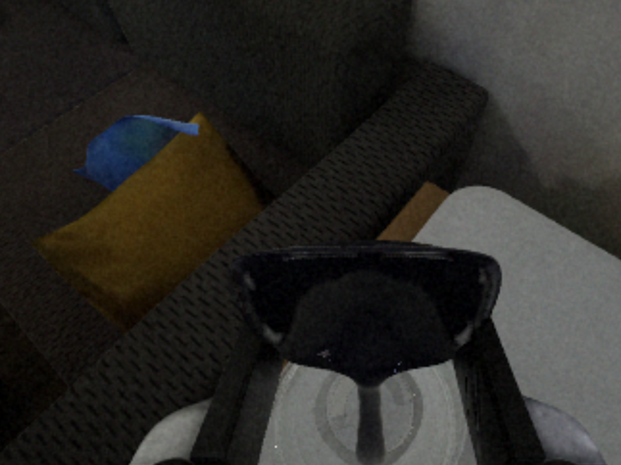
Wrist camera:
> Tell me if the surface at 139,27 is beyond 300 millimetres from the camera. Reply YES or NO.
YES
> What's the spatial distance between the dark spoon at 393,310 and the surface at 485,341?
I'd say 27 millimetres.
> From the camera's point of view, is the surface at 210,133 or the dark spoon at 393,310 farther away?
The surface at 210,133 sits farther back.
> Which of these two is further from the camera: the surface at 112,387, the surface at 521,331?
The surface at 112,387 is further.
